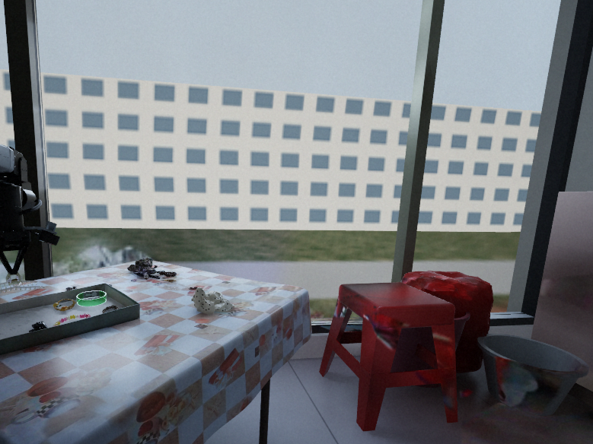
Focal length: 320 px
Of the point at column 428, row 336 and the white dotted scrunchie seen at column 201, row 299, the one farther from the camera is the point at column 428, row 336.
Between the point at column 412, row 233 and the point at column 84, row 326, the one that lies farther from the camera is the point at column 412, row 233.
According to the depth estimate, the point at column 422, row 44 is one hundred eighty centimetres from the camera.
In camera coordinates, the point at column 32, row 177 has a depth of one hundred nineteen centimetres.
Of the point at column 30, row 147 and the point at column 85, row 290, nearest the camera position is the point at column 85, row 290.
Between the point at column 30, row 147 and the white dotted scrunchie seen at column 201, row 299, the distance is one hundred nine centimetres.
